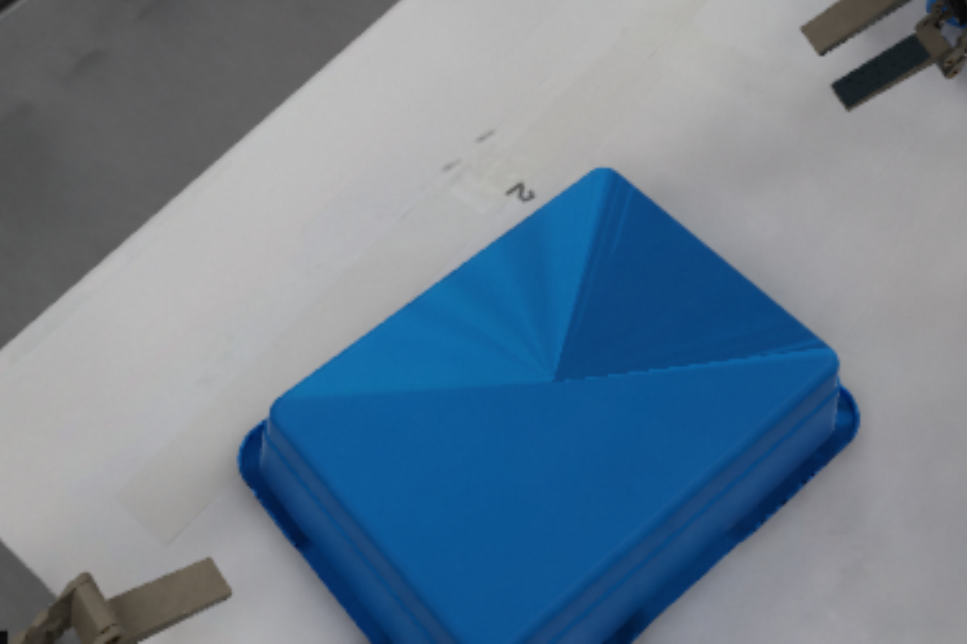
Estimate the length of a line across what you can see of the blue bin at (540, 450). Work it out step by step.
True span ≈ 30.1 cm
Opposite edges: (343, 609), (750, 282)
Span in pixels = √((750 − 343)² + (609 − 282)²) = 522 px
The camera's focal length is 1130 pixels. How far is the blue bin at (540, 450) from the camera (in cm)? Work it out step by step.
Depth = focal length × true span ÷ span in pixels = 1130 × 30.1 ÷ 522 = 65.2 cm
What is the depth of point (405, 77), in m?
0.871
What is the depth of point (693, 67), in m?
0.855
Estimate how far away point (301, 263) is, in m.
0.785
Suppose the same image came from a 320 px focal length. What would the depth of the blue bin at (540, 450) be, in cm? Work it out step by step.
Depth = focal length × true span ÷ span in pixels = 320 × 30.1 ÷ 522 = 18.5 cm
